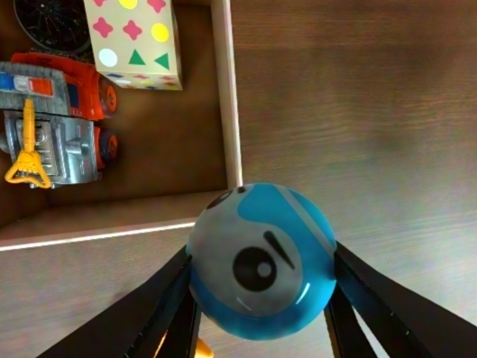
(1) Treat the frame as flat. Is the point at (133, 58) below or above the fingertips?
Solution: Above
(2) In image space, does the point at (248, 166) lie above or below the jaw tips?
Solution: Above
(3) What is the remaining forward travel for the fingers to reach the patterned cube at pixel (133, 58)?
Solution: 13.0 centimetres
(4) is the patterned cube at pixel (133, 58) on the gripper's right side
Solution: No
